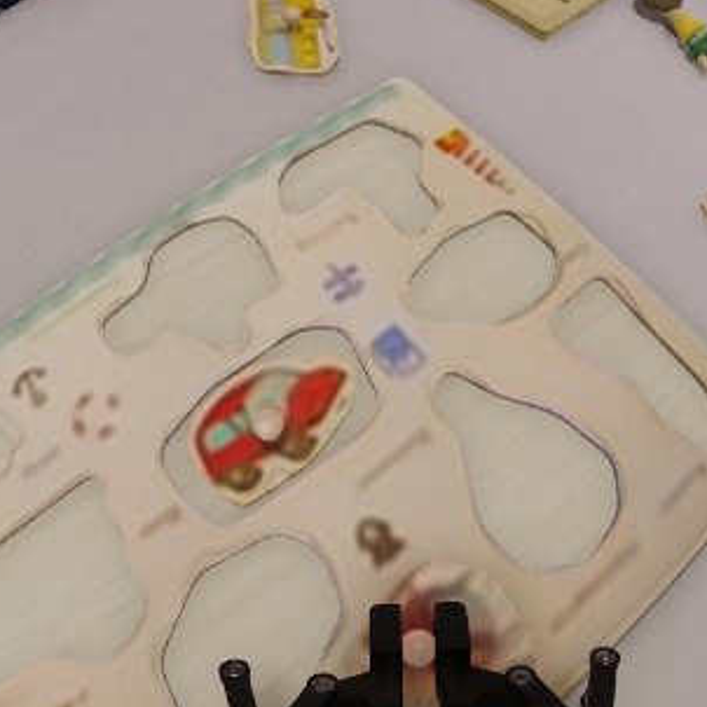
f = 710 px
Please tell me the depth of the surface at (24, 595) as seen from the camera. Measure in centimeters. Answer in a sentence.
The surface at (24, 595) lies at roughly 20.1 centimetres from the camera.
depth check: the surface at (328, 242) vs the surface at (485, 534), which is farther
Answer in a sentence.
Seen from the camera, of the surface at (328, 242) and the surface at (485, 534) the further one is the surface at (328, 242).
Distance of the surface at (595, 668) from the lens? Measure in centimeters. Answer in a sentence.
The surface at (595, 668) has a depth from the camera of 14.5 centimetres.
